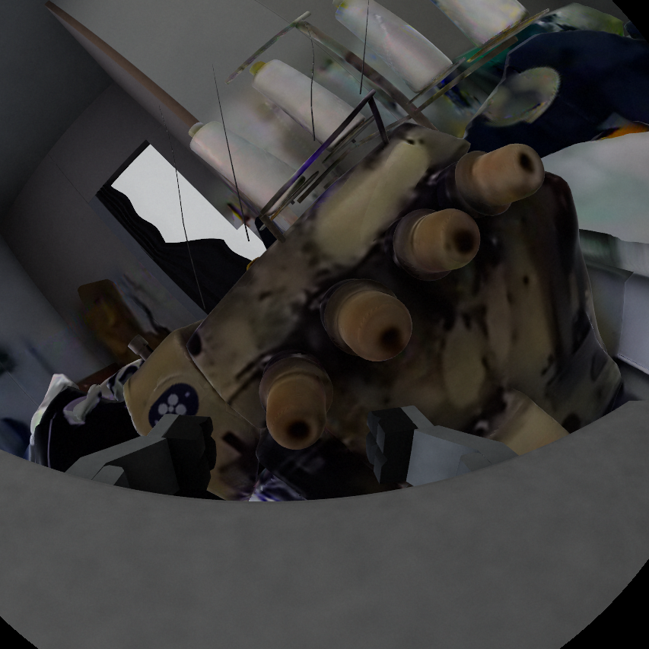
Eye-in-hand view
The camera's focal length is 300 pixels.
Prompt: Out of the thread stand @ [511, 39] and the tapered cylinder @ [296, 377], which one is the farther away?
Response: the thread stand

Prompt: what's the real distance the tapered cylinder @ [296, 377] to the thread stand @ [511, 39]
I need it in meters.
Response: about 0.392 m

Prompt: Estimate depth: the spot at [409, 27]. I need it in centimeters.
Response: about 26.5 cm

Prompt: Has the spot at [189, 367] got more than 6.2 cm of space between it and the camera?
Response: yes

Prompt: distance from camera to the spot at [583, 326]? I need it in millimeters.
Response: about 138 mm

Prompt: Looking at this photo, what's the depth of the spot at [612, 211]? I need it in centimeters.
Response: about 18.8 cm

